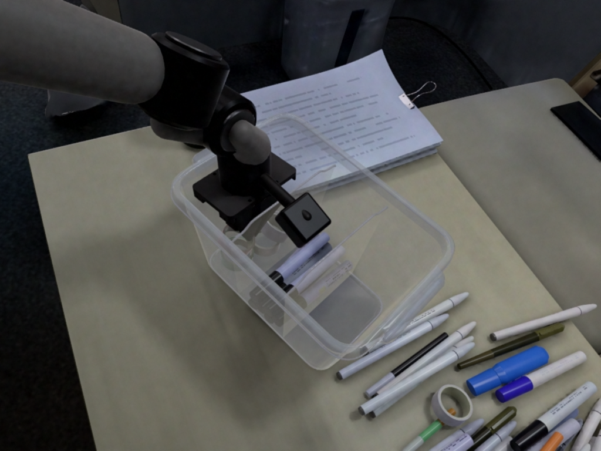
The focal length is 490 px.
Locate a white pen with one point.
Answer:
(547,322)

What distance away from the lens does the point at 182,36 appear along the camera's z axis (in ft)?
1.266

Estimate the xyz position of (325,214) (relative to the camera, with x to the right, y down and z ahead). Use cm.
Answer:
(2.6, -1.1, 49.9)

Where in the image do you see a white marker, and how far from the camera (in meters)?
(551, 370), 0.601 meters

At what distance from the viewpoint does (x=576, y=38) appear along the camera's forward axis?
182.6cm

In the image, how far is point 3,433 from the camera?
3.836 feet

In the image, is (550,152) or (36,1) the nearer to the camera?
(36,1)

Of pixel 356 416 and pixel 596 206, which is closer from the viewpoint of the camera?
pixel 356 416

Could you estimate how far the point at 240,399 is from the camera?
550mm

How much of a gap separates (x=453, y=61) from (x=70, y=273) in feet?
6.818

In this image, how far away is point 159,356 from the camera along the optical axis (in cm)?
56.5

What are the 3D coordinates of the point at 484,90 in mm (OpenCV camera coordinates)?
(815, -599, 2152)

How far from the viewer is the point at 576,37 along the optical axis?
5.994ft

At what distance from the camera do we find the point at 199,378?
1.827 ft

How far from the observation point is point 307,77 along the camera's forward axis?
85.1 cm

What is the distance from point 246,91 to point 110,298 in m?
1.491

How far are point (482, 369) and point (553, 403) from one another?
9.2cm

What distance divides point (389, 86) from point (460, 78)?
1.489 meters

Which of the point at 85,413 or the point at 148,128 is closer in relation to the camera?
the point at 148,128

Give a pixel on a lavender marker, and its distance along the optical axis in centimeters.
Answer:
[284,268], 60.8 centimeters
